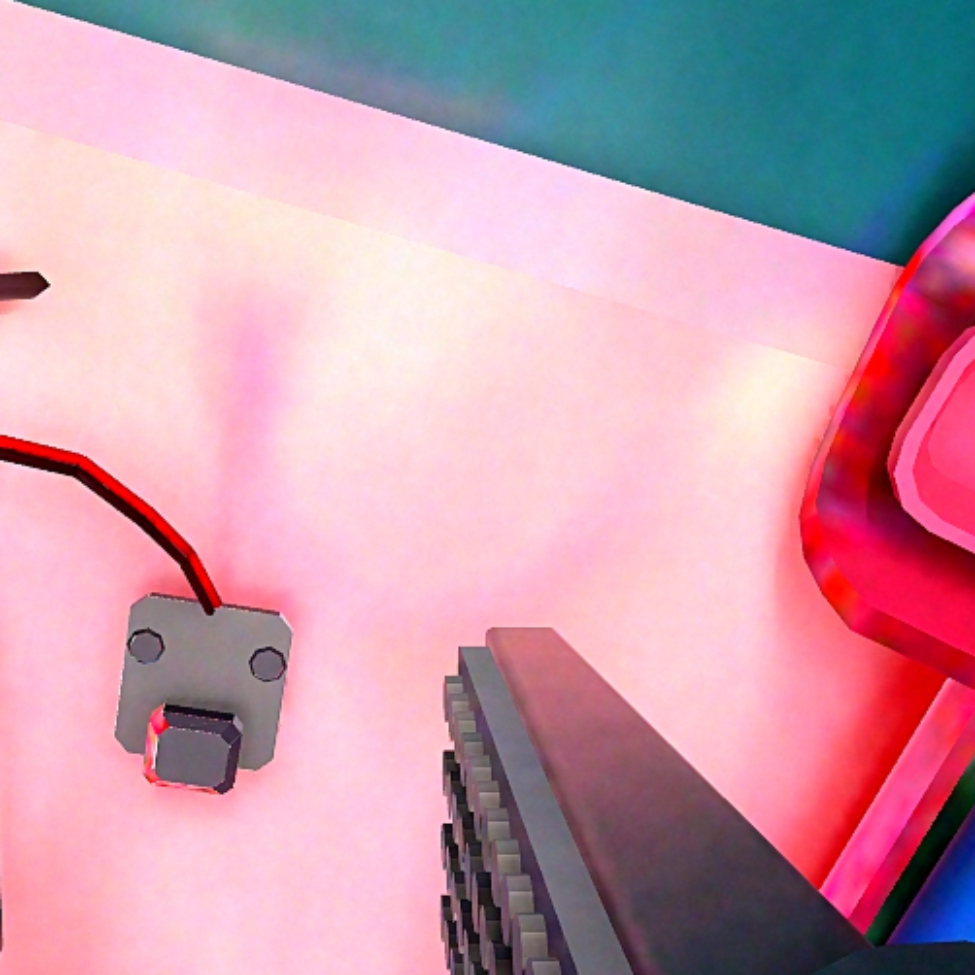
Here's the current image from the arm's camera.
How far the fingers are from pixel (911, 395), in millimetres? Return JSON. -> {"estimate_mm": 85}
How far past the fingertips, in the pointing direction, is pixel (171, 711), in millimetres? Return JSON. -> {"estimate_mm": 49}
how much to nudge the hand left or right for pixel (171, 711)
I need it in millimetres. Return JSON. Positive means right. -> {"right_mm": -8}
